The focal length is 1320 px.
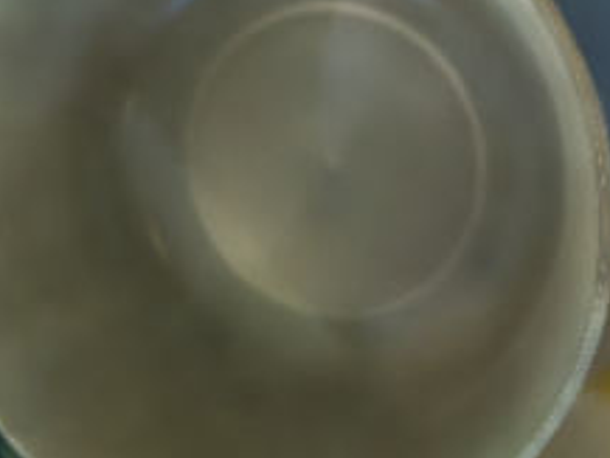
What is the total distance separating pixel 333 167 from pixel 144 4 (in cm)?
5.7

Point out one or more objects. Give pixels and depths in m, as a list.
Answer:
- cream bowl (290, 276): 0.315 m

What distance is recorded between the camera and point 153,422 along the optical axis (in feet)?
0.973

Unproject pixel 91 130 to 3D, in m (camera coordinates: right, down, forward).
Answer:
(-0.050, -0.023, 0.311)

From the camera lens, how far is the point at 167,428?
297mm

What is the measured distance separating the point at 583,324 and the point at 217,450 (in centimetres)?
9.7

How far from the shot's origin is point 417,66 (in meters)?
0.295

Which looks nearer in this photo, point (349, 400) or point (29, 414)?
point (29, 414)

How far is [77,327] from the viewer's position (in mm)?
302

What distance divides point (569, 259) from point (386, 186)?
0.182 feet

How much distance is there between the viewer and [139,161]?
31.8cm

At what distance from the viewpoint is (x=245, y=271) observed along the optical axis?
1.043ft

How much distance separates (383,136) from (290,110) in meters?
0.023

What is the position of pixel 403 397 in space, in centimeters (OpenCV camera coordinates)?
(2.3, 3.9, 30.0)

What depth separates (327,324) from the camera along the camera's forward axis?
0.314m

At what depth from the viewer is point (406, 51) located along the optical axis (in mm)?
295
